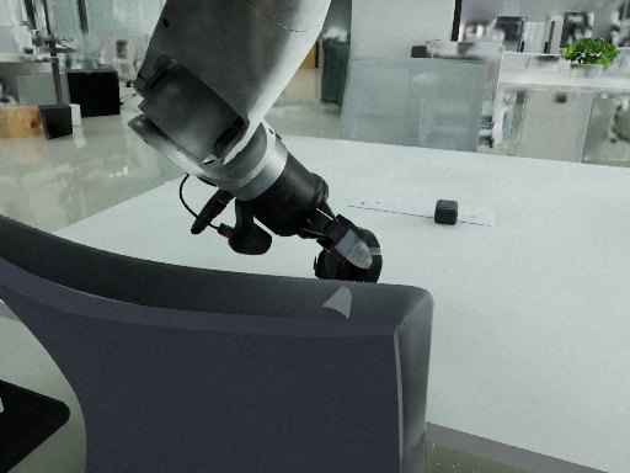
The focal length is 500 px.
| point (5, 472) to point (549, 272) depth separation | 20.6in |
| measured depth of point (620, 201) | 44.5in |
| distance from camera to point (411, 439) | 18.5in |
